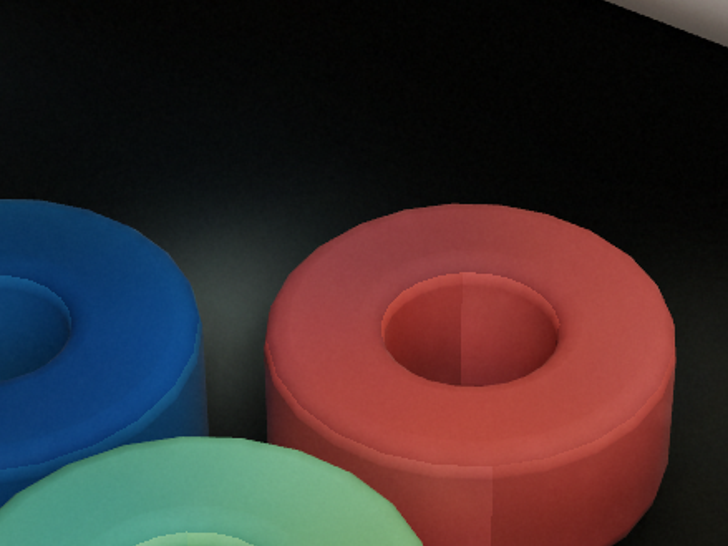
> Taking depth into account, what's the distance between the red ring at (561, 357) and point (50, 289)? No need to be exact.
4 cm
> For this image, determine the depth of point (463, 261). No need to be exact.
25 cm
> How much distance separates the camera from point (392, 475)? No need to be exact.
23 cm
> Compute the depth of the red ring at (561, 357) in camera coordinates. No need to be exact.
24 cm
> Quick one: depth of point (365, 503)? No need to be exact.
22 cm
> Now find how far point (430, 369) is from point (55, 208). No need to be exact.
4 cm
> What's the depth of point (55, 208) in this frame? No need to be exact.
25 cm
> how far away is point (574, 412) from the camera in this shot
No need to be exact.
23 cm
